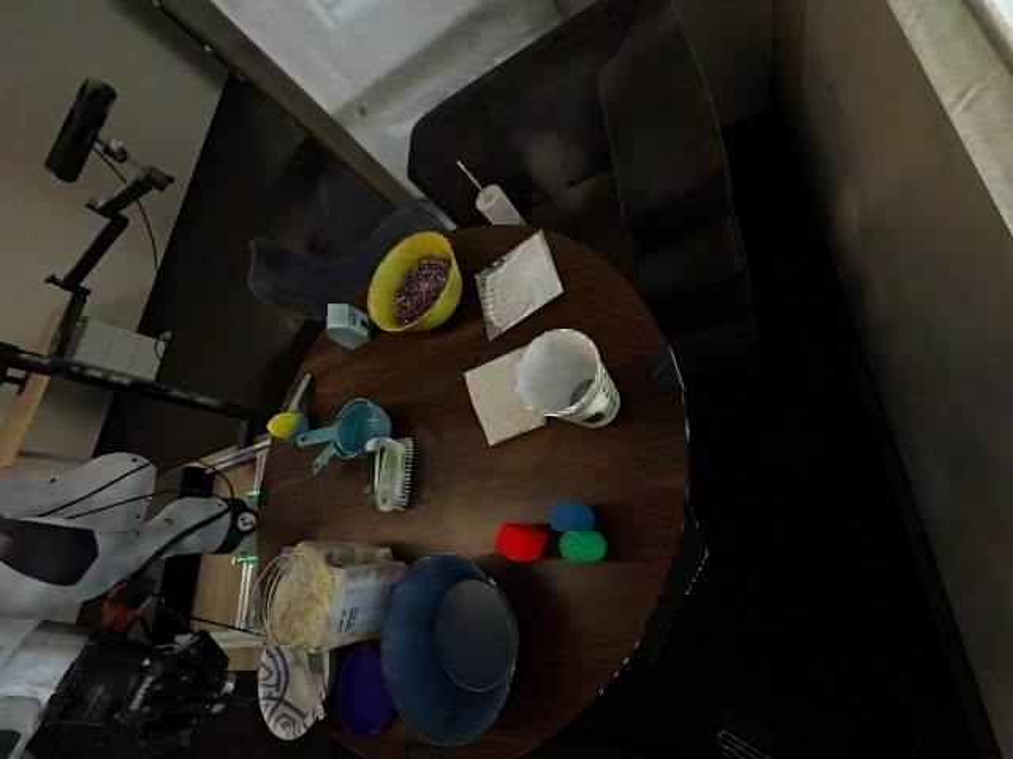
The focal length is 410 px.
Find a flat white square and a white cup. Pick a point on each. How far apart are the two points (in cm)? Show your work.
Flat white square: at (515, 277), depth ≈ 62.5 cm
White cup: at (564, 359), depth ≈ 46.1 cm
Offset across the image ≈ 14.2 cm
Depth offset = 62.5 − 46.1 = 16.4 cm
Distance = √(offset across the image² + depth offset²) = √(14.2² + 16.4²) = 21.7 cm
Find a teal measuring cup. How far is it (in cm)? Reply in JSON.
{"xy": [380, 432], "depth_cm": 61.1}
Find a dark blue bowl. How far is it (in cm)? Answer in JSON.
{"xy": [428, 636], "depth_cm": 50.2}
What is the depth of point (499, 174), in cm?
152.6
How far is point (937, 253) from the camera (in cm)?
68.4
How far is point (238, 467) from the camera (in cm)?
126.8
